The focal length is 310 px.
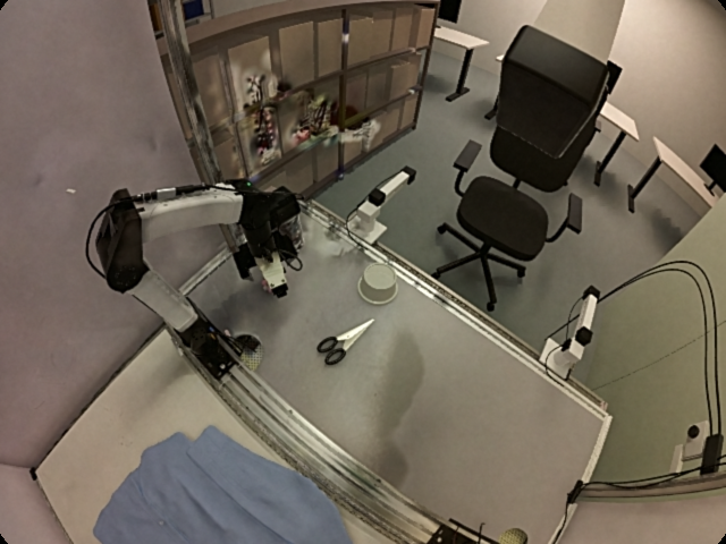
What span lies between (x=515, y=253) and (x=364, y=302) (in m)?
0.892

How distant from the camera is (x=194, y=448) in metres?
0.547

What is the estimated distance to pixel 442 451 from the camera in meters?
0.590

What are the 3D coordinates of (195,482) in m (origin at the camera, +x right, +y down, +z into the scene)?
(-0.376, 0.473, 0.508)

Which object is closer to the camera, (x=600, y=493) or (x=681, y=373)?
(x=600, y=493)

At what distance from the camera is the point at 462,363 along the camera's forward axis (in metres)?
0.707

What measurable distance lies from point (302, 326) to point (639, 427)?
1.349m

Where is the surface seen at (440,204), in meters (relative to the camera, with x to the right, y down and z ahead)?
(0.547, -0.475, 2.091)

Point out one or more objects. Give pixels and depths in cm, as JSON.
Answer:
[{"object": "scissors", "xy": [348, 341], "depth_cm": 71.8}, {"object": "upturned tub", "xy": [374, 292], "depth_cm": 74.2}]

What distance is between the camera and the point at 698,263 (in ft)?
2.769

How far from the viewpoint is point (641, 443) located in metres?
0.698

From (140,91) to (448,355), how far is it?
0.876m

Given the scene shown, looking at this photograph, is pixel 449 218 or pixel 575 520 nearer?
pixel 575 520

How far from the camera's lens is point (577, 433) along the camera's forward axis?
1.969 feet

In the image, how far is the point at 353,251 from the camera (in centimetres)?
86.6

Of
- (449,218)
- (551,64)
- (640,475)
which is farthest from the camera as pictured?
(449,218)

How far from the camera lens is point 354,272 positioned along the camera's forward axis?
0.828 m

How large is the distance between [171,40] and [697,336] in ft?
5.947
